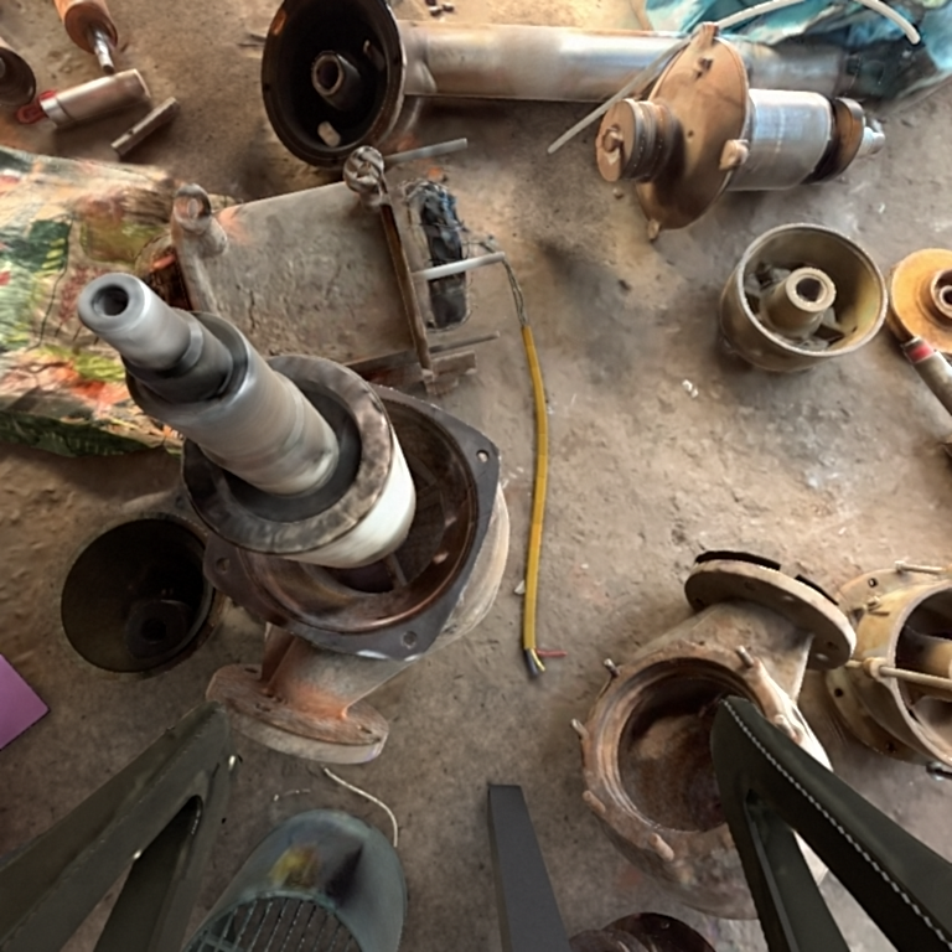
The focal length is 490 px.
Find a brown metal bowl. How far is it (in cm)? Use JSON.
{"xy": [796, 315], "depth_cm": 75.9}
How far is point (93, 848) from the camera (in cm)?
6.0
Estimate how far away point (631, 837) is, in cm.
49.2
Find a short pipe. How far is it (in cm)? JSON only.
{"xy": [159, 115], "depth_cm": 89.5}
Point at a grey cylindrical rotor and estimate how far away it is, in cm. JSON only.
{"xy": [304, 466], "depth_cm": 21.5}
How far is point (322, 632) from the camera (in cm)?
40.3
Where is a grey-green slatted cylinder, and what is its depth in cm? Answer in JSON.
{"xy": [346, 860], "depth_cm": 57.2}
